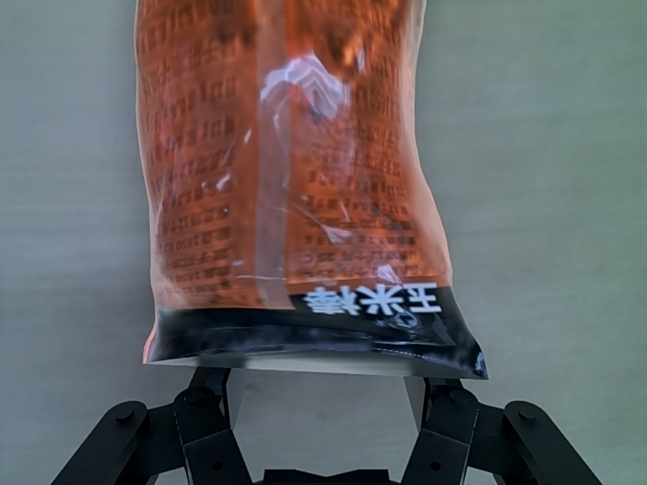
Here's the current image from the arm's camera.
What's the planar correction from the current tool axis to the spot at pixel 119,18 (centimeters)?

left by 7.3 centimeters / up by 11.9 centimeters

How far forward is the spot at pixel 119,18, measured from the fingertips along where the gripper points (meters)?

0.027 meters

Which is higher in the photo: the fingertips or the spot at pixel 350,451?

the fingertips

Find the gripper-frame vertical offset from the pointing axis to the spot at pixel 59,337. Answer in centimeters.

down by 1.2 centimeters

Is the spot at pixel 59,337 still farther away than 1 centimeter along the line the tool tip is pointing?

yes

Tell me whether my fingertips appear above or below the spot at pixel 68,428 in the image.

above

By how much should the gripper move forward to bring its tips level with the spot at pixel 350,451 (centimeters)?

2.5 centimeters

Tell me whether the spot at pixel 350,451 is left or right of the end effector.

right

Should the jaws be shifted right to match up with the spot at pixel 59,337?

no

